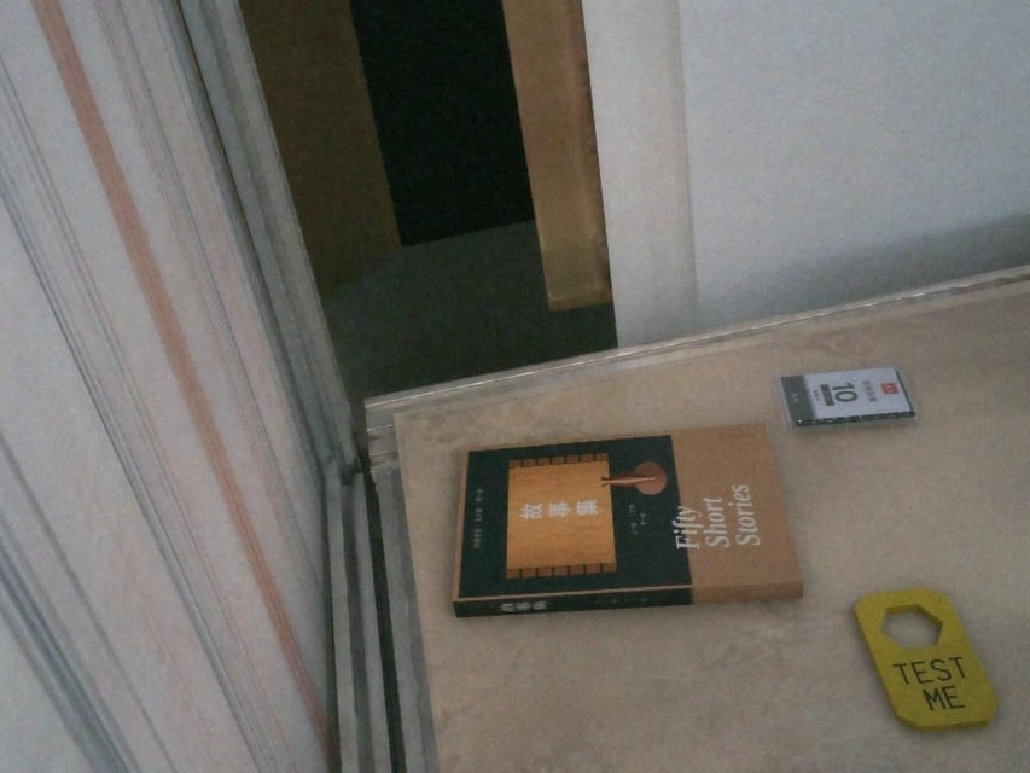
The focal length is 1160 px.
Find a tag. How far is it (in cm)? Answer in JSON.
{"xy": [962, 698], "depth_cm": 58.1}
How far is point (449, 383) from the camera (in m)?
0.901
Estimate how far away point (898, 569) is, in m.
0.661
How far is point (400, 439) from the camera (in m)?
0.834
